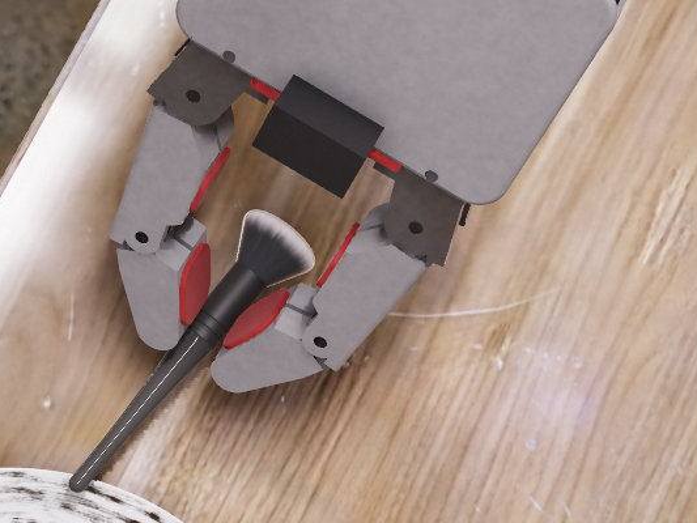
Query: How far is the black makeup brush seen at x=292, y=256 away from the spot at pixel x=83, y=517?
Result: Estimated: 14.5 cm.
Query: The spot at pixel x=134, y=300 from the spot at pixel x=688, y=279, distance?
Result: About 28.7 cm apart.
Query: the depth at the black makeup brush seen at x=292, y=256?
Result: Looks like 100.7 cm.
